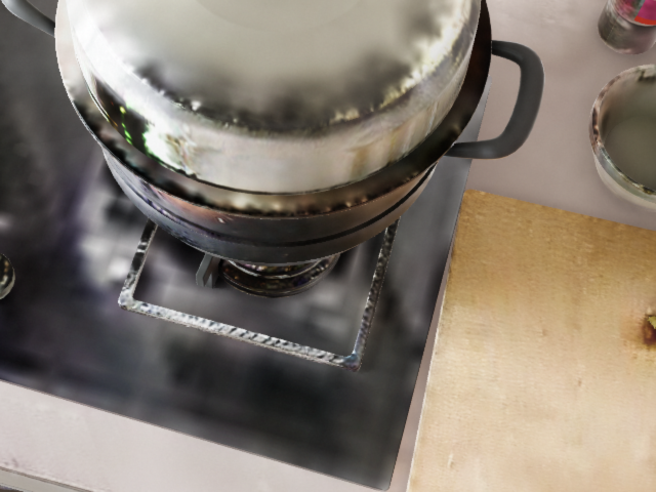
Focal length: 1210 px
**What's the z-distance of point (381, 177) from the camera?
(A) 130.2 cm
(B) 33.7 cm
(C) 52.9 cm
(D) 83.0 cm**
D

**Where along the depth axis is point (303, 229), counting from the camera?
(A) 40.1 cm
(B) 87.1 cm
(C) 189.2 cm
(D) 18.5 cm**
B

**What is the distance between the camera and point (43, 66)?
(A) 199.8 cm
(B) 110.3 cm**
B

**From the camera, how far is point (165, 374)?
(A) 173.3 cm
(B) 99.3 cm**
B

